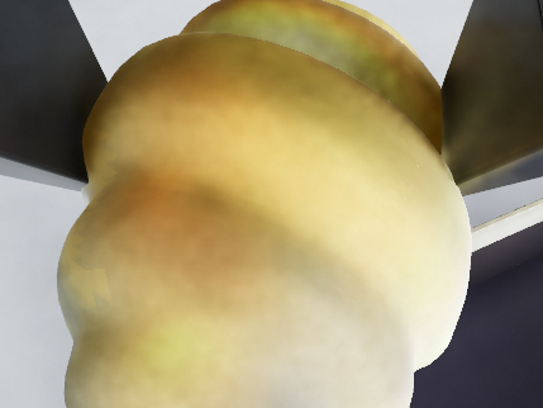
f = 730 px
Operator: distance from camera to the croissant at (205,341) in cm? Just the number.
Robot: 9.1
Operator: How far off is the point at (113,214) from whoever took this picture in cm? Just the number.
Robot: 9.5
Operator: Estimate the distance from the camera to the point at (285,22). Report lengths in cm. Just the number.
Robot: 10.7
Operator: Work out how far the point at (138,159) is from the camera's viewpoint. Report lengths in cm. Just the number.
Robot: 9.8
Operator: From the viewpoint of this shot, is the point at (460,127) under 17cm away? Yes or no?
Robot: yes
